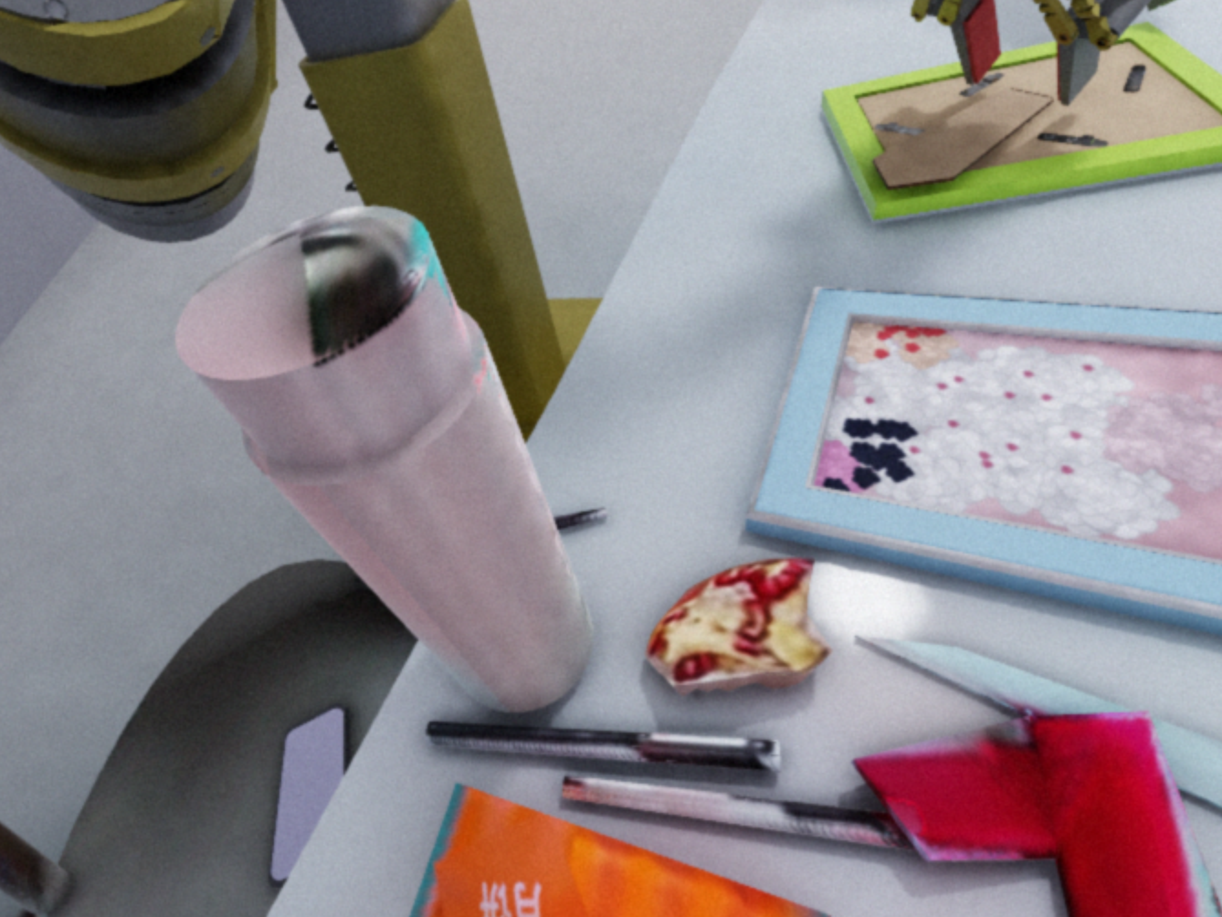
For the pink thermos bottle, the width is 6 cm.
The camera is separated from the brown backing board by 43 cm.
